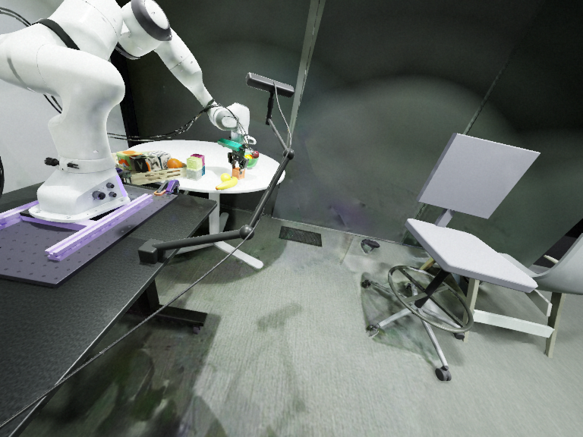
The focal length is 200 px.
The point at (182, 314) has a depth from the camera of one hundred seven centimetres.
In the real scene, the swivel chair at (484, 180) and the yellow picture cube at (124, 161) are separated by one hundred eighty-nine centimetres, point to point.
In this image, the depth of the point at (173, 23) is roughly one hundred fifty-five centimetres.
